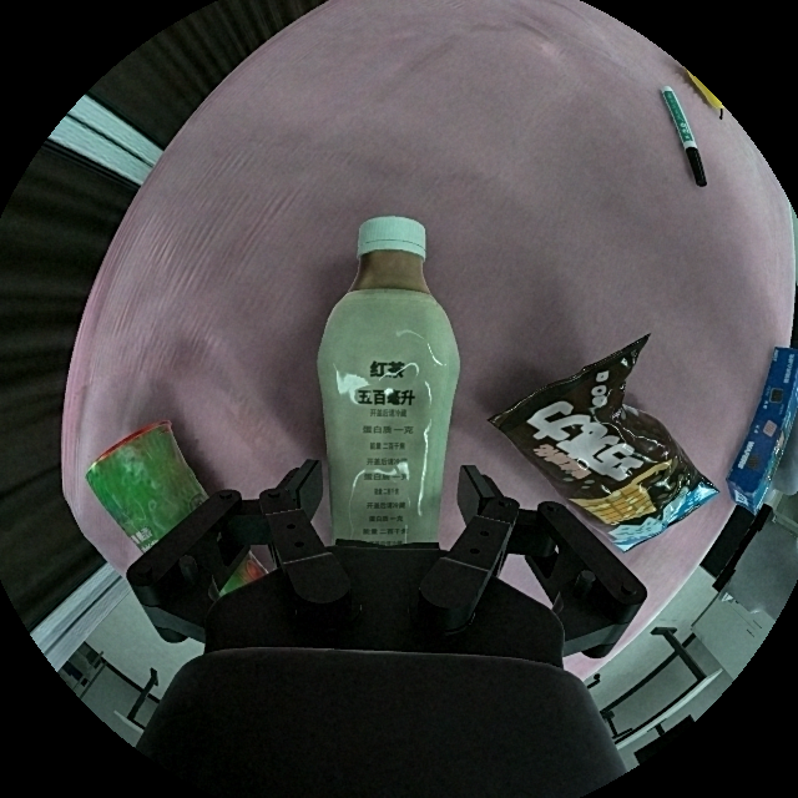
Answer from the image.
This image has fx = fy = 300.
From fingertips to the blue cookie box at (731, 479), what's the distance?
15.2 inches
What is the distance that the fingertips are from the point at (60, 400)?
13.1 inches
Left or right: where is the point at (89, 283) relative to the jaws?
left
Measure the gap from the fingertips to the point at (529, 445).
3.0 inches
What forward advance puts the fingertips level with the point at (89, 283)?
1.6 inches
